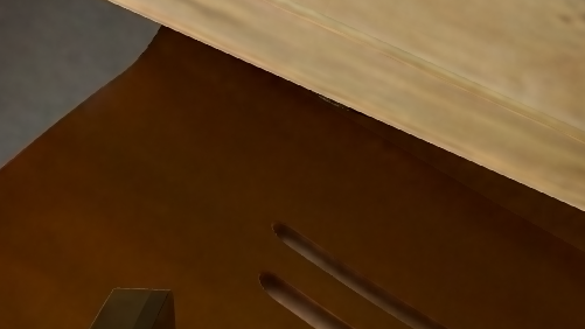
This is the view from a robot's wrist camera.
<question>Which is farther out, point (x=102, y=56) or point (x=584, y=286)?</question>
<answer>point (x=102, y=56)</answer>
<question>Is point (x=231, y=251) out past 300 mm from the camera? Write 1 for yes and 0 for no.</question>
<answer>1</answer>
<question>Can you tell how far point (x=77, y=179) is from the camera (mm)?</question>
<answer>429</answer>
